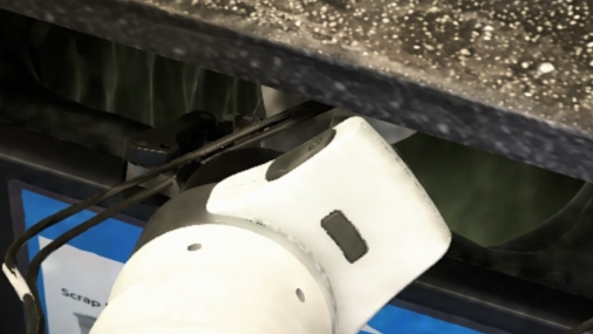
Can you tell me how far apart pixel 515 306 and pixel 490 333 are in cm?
2.4

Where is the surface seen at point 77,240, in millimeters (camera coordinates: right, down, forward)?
(-108, 36, 1331)

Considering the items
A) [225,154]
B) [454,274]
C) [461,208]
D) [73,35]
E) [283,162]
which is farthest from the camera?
[461,208]

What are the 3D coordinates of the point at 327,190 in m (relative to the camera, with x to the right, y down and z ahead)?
(0.012, 0.009, 1.037)

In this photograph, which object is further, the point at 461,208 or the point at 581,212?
the point at 461,208

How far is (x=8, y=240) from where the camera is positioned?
1.363 metres

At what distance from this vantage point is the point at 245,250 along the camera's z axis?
1.018 m

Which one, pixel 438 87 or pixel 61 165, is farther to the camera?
pixel 61 165

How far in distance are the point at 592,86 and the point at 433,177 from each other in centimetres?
76.4

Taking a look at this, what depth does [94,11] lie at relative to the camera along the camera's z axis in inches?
44.91

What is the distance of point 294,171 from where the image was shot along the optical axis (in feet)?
3.399

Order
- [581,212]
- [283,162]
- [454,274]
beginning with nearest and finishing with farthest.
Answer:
[283,162], [454,274], [581,212]

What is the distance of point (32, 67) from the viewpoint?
137.7 centimetres

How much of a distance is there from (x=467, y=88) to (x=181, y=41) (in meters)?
0.125

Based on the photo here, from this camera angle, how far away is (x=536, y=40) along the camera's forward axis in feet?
3.663

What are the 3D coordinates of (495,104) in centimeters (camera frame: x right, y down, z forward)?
(8.1, -2.5, 109.9)

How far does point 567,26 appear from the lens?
1.120 metres

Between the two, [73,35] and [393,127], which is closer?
[393,127]

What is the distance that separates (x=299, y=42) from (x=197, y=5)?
4.6cm

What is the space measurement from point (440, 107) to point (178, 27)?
0.115 meters

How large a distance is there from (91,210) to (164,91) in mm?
320

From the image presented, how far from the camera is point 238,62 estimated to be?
113.5 centimetres

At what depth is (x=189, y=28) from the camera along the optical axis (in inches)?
44.38
